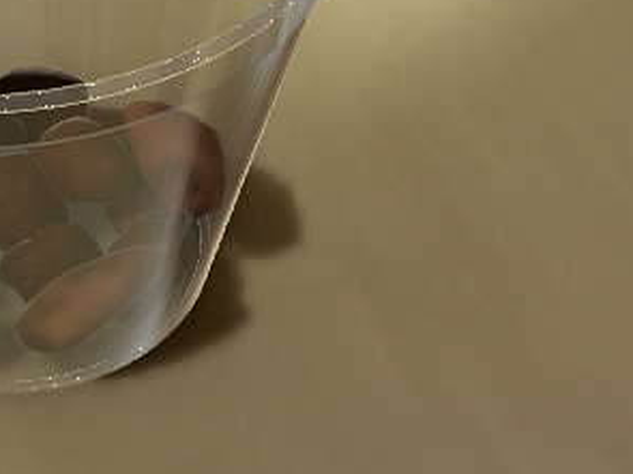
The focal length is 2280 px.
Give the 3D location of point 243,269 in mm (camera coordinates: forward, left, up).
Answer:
(311, 10, -4)

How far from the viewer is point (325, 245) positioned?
1.033 feet

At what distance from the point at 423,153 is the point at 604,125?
0.027 metres

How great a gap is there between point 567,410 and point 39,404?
0.068 m

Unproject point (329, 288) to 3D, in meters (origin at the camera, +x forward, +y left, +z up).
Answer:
(0.309, -0.002, -0.007)

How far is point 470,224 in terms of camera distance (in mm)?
319

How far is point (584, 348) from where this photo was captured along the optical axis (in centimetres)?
30.4

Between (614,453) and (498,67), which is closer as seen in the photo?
(614,453)

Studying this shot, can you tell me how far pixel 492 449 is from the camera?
291 mm

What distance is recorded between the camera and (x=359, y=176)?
324 millimetres

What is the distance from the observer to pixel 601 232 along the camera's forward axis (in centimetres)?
31.9

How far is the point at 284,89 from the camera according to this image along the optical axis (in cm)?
33.6

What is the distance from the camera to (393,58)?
0.342 m

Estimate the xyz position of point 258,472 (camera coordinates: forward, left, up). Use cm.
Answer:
(28.7, 0.7, -3.0)

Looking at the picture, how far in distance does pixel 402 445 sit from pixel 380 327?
20 mm

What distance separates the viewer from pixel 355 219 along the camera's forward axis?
31.8cm
